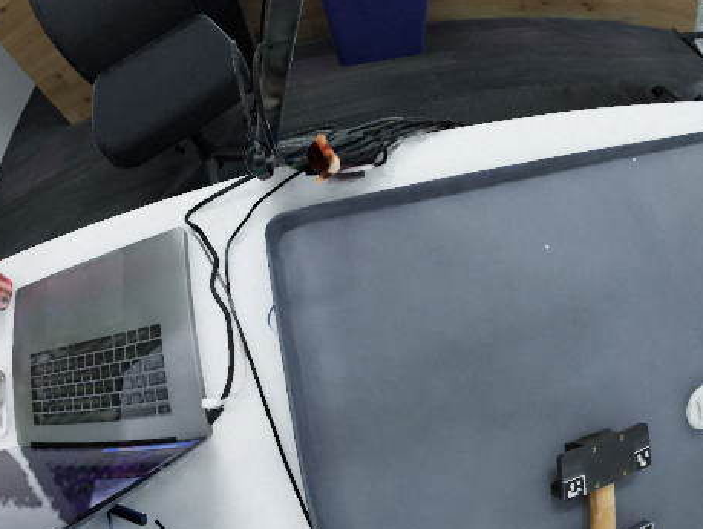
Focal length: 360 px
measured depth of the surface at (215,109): 89 centimeters
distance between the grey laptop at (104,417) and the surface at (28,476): 14 centimeters
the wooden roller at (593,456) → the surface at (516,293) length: 18 centimeters
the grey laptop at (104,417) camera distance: 33 centimeters
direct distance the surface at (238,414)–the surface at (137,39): 125 centimeters
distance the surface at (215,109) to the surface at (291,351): 81 centimeters
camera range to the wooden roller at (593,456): 24 centimeters
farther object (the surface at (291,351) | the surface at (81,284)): the surface at (81,284)
